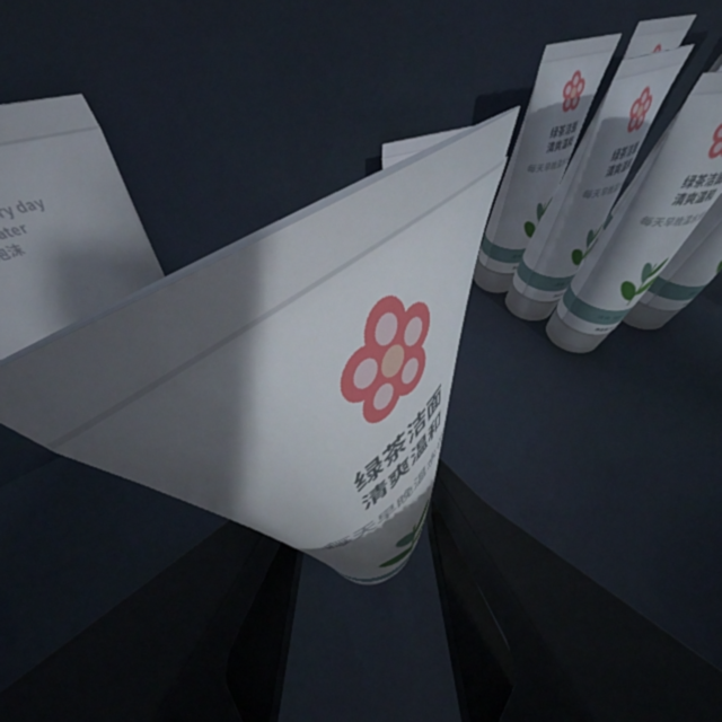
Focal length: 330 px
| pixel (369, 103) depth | 16.5 centimeters |
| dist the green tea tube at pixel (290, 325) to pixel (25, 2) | 14.5 centimeters |
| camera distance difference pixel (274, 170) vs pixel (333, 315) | 12.7 centimeters |
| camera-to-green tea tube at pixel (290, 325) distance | 2.9 centimeters |
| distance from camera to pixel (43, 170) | 7.8 centimeters |
